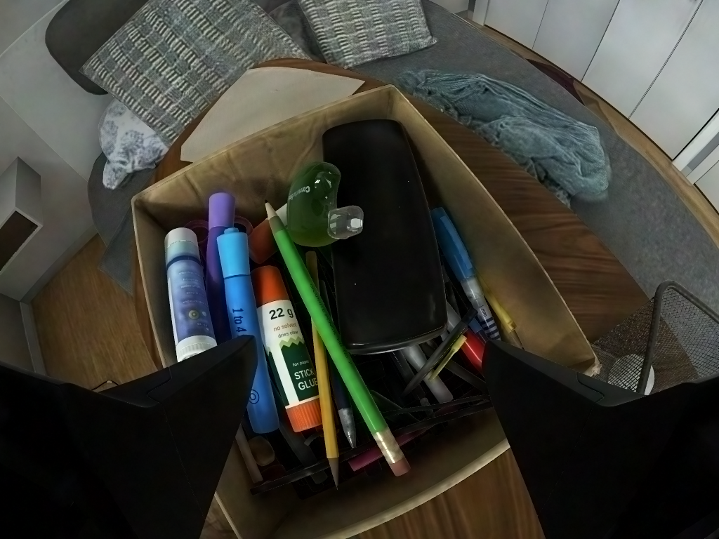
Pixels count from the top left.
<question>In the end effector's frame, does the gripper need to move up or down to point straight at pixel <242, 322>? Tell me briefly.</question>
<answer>Shift down.</answer>
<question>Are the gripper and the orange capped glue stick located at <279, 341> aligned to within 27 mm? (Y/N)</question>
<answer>N.</answer>
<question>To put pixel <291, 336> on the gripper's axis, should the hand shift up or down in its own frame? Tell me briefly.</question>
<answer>Move the gripper down.</answer>
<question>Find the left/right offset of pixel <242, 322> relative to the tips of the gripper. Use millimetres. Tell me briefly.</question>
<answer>Close to 66 mm to the left.</answer>
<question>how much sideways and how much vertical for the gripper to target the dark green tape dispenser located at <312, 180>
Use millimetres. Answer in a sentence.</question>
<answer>Move the gripper 28 mm to the left and 52 mm up.</answer>
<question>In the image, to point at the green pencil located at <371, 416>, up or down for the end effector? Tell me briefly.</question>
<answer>Down, toward the green pencil located at <371, 416>.</answer>
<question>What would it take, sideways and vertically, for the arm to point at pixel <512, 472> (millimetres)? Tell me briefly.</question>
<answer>You'd go 115 mm to the right and 155 mm down.</answer>
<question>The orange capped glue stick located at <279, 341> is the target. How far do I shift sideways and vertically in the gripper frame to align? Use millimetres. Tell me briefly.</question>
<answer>Shift 46 mm to the left and 32 mm down.</answer>
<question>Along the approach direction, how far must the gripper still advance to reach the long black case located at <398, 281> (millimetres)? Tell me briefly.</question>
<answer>79 mm.</answer>
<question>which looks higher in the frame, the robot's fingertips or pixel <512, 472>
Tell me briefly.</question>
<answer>The robot's fingertips are higher in the frame.</answer>
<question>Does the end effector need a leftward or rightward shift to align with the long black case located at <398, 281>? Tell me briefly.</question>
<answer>Right for the long black case located at <398, 281>.</answer>
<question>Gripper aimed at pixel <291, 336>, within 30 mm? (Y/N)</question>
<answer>N.</answer>
